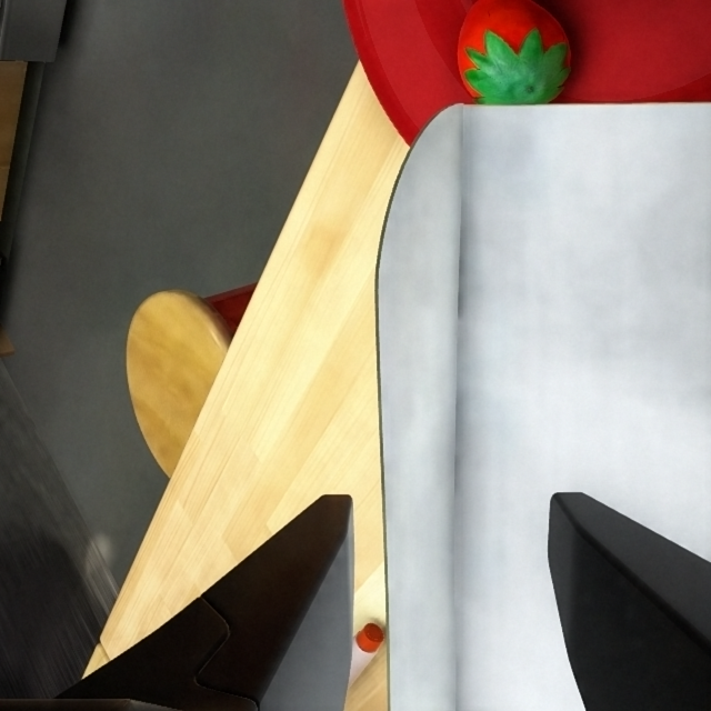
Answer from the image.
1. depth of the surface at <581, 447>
The surface at <581, 447> is at a depth of 13.1 cm.
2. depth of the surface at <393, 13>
The surface at <393, 13> is at a depth of 35.5 cm.
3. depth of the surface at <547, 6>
The surface at <547, 6> is at a depth of 31.5 cm.
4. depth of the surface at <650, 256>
The surface at <650, 256> is at a depth of 11.8 cm.
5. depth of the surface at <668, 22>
The surface at <668, 22> is at a depth of 28.3 cm.
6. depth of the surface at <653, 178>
The surface at <653, 178> is at a depth of 11.5 cm.
